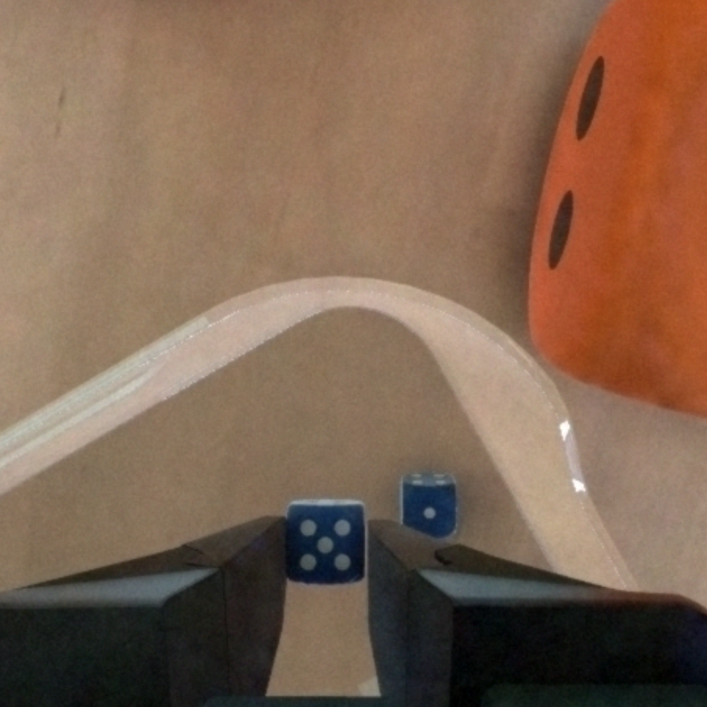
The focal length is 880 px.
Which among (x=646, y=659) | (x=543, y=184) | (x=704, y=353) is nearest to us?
(x=646, y=659)

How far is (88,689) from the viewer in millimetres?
89

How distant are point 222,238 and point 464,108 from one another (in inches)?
2.72

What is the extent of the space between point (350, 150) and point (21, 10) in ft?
0.288

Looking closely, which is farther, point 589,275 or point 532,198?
point 532,198

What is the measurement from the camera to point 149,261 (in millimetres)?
228

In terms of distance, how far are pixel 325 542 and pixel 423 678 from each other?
53 mm

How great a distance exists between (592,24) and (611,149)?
0.241 ft

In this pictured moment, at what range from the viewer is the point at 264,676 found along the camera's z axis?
5.27 inches

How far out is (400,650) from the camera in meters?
0.114

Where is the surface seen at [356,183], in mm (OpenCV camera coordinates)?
(1, -43, 225)

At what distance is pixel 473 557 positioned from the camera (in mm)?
113

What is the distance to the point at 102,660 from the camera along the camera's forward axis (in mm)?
88

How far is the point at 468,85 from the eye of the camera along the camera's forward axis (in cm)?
22.1

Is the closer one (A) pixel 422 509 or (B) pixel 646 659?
(B) pixel 646 659

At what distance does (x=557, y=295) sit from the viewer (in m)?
0.180

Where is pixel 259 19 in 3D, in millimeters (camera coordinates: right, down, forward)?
(-23, -82, 219)
